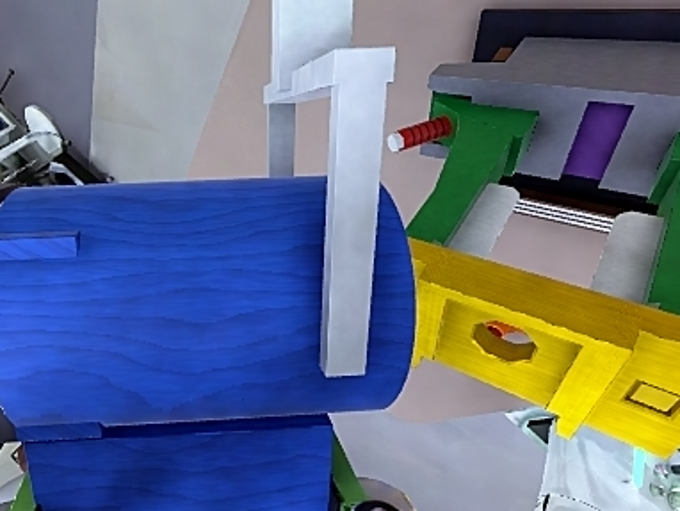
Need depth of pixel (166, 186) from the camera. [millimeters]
Depth: 101 mm.

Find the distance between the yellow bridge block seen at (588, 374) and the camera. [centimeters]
21.2 cm, roughly.

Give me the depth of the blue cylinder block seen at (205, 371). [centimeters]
Around 8.9 cm.

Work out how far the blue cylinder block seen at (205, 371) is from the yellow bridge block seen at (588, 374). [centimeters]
Straight line: 17.3 cm.

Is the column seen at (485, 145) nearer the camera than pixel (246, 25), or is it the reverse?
The column seen at (485, 145) is the nearer one.

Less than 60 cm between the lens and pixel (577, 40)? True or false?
true

